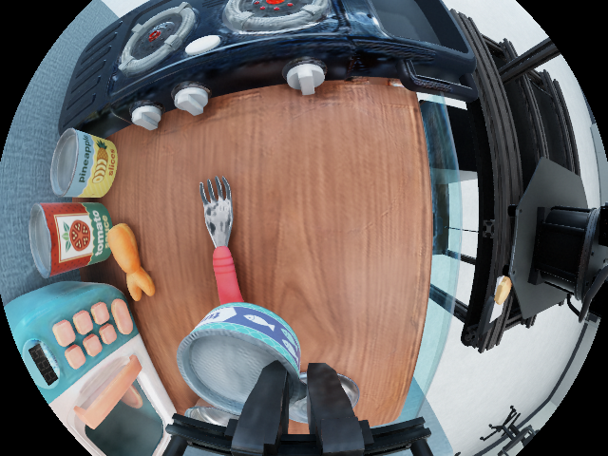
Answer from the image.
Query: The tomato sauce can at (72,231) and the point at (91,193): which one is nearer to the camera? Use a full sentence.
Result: Of the tomato sauce can at (72,231) and the point at (91,193), nearest the camera position is the tomato sauce can at (72,231).
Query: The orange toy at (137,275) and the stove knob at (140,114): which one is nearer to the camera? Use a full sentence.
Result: Of the orange toy at (137,275) and the stove knob at (140,114), nearest the camera position is the stove knob.
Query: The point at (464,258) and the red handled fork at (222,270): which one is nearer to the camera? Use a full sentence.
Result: Of the point at (464,258) and the red handled fork at (222,270), nearest the camera position is the red handled fork at (222,270).
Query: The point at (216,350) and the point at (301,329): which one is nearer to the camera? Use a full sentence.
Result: Of the point at (216,350) and the point at (301,329), nearest the camera position is the point at (216,350).
